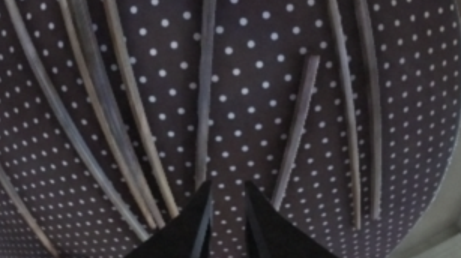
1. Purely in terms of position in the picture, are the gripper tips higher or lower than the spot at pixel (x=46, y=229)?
higher
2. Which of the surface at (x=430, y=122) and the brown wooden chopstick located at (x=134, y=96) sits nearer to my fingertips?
the brown wooden chopstick located at (x=134, y=96)
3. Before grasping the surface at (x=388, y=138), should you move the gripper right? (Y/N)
Y
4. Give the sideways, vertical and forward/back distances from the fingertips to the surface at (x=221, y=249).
left: 0.00 metres, down: 0.12 metres, forward: 0.05 metres
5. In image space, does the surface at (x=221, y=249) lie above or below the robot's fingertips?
below
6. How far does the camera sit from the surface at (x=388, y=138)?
roughly 0.16 metres
